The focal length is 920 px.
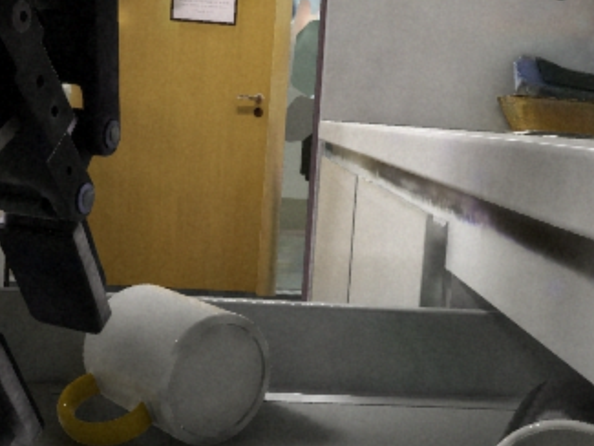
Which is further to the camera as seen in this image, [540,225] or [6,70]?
[540,225]

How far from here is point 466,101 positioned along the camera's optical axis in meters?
1.759

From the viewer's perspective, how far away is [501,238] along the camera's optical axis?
0.558 m

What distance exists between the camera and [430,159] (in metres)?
0.656

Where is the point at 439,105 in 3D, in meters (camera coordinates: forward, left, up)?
(1.757, -0.276, 0.228)

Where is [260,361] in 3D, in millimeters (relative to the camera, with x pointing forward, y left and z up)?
(579, 23, -87)

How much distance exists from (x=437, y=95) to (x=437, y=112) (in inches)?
1.25

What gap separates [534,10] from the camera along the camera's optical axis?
1.745 m

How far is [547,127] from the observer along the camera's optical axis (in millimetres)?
1630

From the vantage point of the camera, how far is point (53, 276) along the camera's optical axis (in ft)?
0.793

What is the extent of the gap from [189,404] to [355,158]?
840mm

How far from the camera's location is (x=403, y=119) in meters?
1.757

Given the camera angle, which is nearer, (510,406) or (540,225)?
(540,225)

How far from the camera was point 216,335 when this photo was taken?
0.554m

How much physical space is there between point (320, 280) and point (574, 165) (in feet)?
4.032

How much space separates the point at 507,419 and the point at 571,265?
0.775 feet

